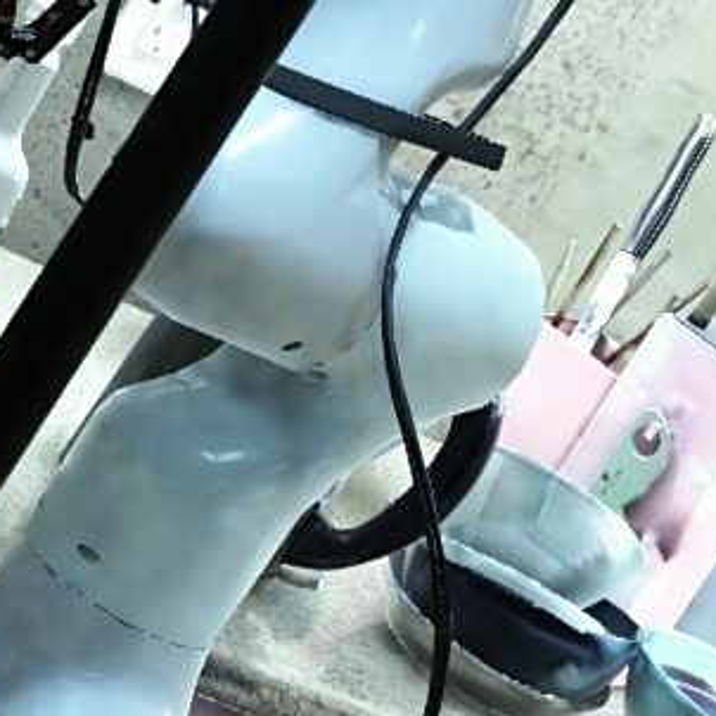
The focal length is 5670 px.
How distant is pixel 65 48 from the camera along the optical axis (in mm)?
3830

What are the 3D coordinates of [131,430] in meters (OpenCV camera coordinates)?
(-0.109, 0.035, 2.742)

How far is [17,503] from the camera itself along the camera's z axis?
11.019 ft

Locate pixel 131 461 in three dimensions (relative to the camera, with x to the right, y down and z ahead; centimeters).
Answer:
(-10.9, 5.0, 273.3)

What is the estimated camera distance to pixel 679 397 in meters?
3.75

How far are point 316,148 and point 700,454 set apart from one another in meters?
1.10

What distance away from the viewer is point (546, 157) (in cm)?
404.8

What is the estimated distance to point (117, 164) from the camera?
7.573 ft

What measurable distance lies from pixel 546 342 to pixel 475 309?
1048 millimetres

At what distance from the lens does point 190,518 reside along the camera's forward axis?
107.46 inches

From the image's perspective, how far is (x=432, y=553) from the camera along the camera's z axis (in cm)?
265.3

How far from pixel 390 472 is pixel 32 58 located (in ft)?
2.23

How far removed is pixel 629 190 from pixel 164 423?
1.39 meters

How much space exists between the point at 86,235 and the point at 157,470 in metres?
0.43

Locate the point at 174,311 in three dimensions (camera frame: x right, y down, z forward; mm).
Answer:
(-87, -22, 2693)

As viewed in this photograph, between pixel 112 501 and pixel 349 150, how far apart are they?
20.9 centimetres

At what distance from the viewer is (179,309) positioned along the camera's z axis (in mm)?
2688

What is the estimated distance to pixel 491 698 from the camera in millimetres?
3547
